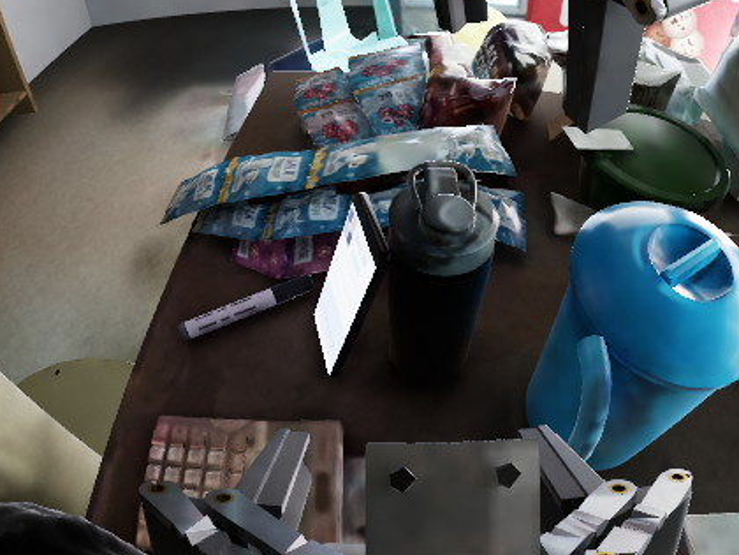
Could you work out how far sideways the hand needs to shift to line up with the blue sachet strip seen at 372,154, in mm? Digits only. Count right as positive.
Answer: -26
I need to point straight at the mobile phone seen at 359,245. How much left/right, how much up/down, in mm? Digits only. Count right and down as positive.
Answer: (-30, -73)
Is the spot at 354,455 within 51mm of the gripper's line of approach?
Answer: No
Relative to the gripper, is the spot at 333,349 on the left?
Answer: Yes
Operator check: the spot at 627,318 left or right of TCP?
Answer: right
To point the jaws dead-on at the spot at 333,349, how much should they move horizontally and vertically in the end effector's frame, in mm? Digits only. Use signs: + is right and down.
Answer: (-55, 16)
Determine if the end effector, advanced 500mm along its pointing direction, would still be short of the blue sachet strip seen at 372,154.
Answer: No
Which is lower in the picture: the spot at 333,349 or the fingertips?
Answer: The fingertips
